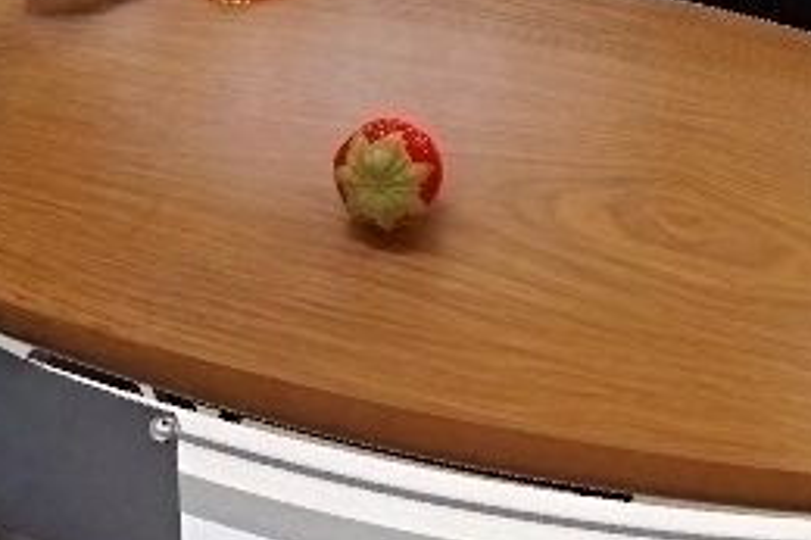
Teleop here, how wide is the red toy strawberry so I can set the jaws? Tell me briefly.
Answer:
Width-wise, the red toy strawberry comes in at 1.5 in.
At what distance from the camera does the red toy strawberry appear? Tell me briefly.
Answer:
The distance from the camera to the red toy strawberry is 9.3 in.
